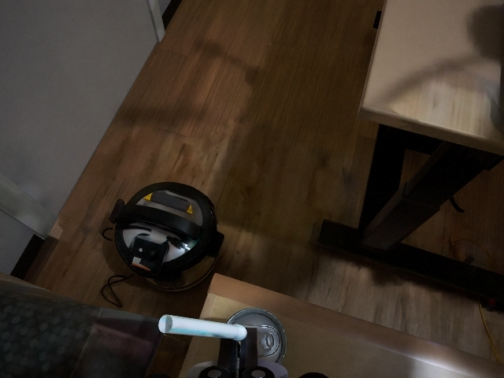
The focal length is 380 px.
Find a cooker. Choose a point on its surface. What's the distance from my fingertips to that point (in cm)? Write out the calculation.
Where the fingertips would meet: at (240, 346), depth ≈ 18.3 cm
Cooker: at (176, 252), depth ≈ 97.2 cm
Forward = object depth - fingertip depth = 97.2 - 18.3 = 78.9 cm
Right of the fingertips ≈ -19.1 cm
Down from the fingertips ≈ 8.8 cm
Total distance = sqrt(forward^2 + right^2 + down^2) = sqrt(78.9^2 + (-19.1)^2 + 8.8^2) = 81.7 cm
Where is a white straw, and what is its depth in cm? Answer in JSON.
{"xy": [204, 330], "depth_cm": 13.9}
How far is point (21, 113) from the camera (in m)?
0.977
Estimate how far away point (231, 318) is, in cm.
31.2
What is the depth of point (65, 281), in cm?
117.3
